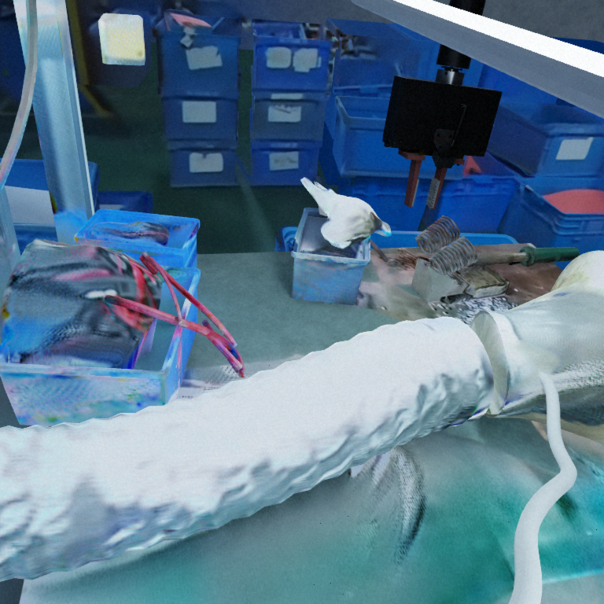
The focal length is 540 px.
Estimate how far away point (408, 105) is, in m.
0.71
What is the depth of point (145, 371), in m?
0.47
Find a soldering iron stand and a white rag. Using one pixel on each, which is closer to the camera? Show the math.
Soldering iron stand: pixel (479, 278), depth ≈ 78.8 cm
White rag: pixel (353, 219), depth ≈ 71.5 cm
Compare the depths: 71.5 < 78.8
Answer: white rag
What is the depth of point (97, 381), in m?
0.48
